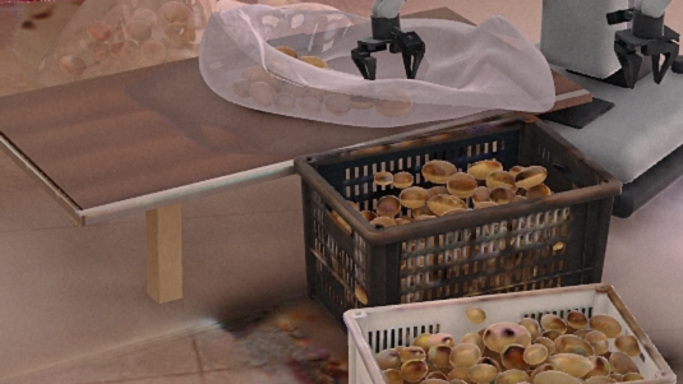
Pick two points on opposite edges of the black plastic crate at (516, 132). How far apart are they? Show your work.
Physical span ≈ 60.1 cm
Edges: (305, 249), (621, 192)
Span in the image = √((621 − 305)² + (249 − 192)²) = 321 px
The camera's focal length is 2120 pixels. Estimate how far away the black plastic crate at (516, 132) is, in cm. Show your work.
Distance = focal length × physical span ÷ span in the image = 2120 × 60.1 ÷ 321 = 396.9 cm
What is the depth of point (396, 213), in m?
3.965
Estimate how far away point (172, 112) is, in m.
4.120
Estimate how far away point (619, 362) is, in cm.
337.6
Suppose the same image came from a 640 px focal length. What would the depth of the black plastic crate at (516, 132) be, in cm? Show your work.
Distance = focal length × physical span ÷ span in the image = 640 × 60.1 ÷ 321 = 119.8 cm
